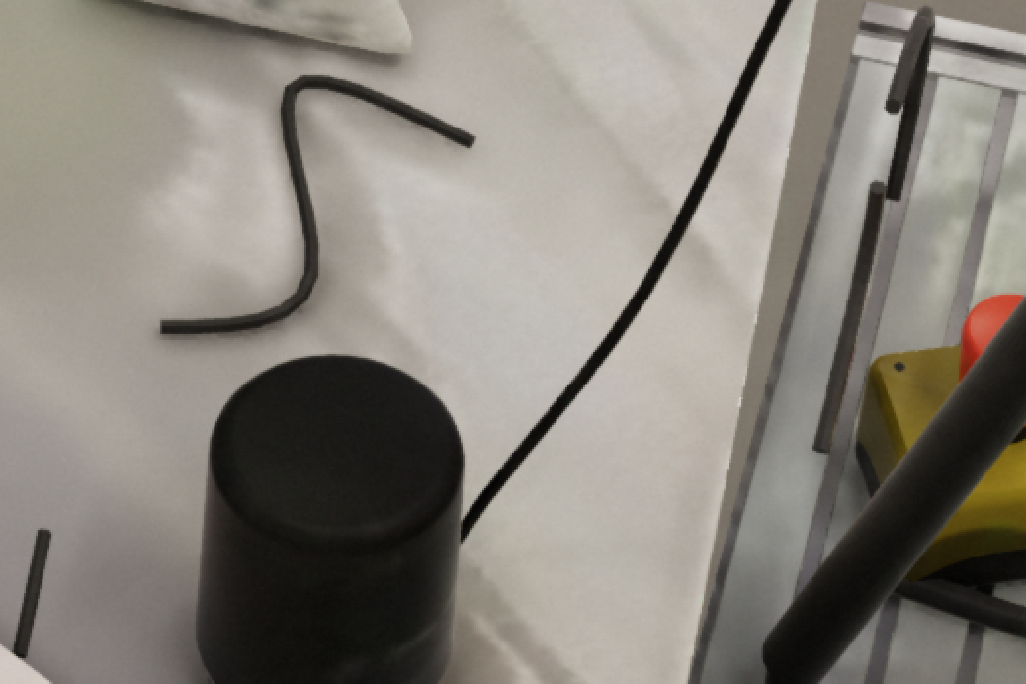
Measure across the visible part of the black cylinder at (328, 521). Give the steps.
True span ≈ 7.8 cm
Edge pixels: (204, 514), (460, 529)
Apparent span = √((460 − 204)² + (529 − 514)²) = 256 px
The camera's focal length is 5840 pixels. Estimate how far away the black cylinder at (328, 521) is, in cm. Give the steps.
Distance = focal length × true span ÷ apparent span = 5840 × 7.8 ÷ 256 = 177.9 cm
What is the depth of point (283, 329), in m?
1.94
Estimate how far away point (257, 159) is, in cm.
198.9
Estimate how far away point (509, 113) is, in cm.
200.9
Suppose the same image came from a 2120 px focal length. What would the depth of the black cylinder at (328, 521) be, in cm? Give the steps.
Distance = focal length × true span ÷ apparent span = 2120 × 7.8 ÷ 256 = 64.6 cm
